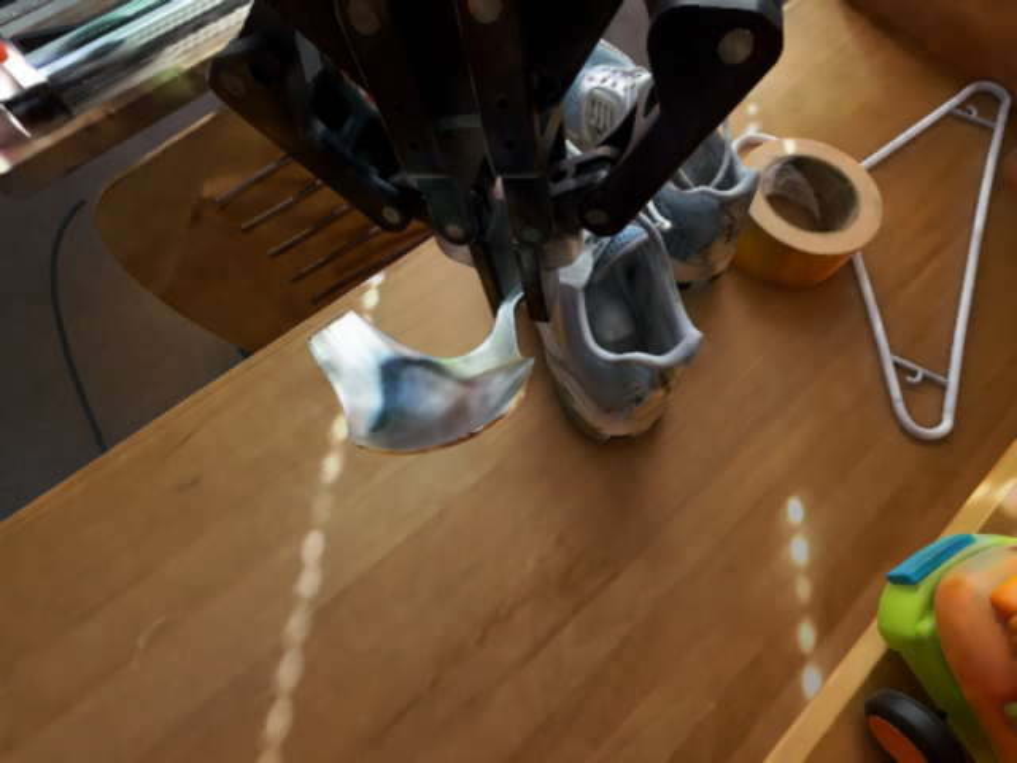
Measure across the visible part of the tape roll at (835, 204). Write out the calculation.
Actual span ≈ 12.3 cm
Edges: (801, 285), (818, 141)
Apparent span = √((818 - 801)² + (285 - 141)²) = 145 px
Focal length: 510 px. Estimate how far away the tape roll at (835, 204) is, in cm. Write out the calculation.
Depth = focal length · actual span / apparent span = 510 · 12.3 / 145 = 43.3 cm
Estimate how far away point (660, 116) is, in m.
0.106
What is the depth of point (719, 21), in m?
0.089
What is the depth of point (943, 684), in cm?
17.2
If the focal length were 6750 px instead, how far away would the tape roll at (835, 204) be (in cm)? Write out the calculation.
Depth = focal length · actual span / apparent span = 6750 · 12.3 / 145 = 572.6 cm
